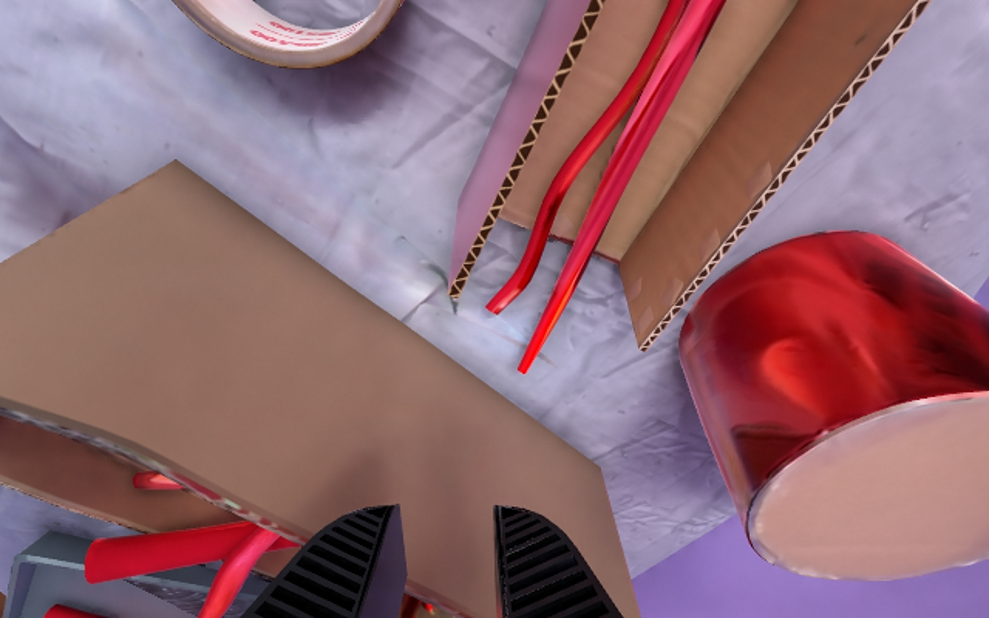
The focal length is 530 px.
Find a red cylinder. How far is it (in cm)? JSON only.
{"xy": [827, 451], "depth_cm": 20.4}
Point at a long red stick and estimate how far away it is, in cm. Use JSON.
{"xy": [632, 142], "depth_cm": 22.1}
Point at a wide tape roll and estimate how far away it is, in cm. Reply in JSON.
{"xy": [255, 25], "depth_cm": 19.0}
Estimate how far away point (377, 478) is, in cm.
21.1
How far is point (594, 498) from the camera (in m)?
0.34
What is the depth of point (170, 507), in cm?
37.5
